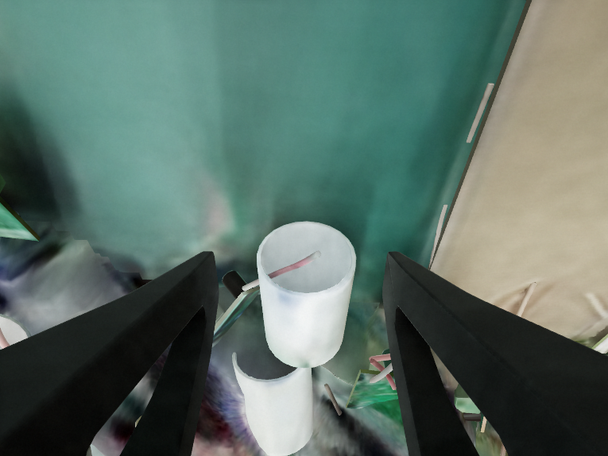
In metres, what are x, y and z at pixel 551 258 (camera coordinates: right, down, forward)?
(0.077, 0.010, 0.126)

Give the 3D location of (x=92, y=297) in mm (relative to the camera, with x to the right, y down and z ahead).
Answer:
(-70, 23, 134)

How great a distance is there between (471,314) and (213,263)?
63 millimetres

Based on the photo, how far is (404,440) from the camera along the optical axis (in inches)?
5.93

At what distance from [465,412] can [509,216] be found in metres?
0.083

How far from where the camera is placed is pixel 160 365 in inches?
5.96

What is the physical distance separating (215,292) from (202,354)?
0.058 ft

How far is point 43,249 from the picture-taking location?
122mm

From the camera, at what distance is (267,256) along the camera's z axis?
117 millimetres

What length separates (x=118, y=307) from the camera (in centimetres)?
6.3

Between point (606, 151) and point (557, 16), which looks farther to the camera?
point (606, 151)

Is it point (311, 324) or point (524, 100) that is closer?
point (524, 100)

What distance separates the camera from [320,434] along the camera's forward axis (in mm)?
156

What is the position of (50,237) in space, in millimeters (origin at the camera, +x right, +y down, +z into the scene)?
(-77, 3, 123)

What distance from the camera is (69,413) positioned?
0.142 feet

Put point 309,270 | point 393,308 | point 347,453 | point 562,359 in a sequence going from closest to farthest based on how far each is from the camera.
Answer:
1. point 562,359
2. point 393,308
3. point 309,270
4. point 347,453

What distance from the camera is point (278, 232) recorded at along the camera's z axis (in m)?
0.116

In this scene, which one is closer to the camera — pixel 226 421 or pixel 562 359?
pixel 562 359

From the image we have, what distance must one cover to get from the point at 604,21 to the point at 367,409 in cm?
13.8

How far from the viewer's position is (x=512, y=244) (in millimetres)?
122

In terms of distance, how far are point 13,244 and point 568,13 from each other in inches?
5.84

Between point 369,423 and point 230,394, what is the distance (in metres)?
0.056

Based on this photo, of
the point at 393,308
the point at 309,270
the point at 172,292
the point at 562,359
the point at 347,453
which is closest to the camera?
the point at 562,359
